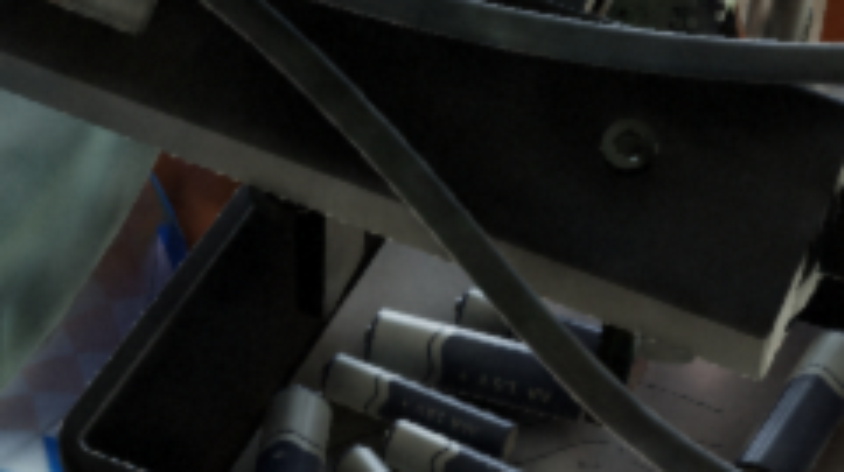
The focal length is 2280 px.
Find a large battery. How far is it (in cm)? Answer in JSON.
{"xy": [838, 368], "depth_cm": 49.0}
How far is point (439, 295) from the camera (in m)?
0.526
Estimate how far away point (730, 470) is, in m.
0.260
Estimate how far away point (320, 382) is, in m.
0.505
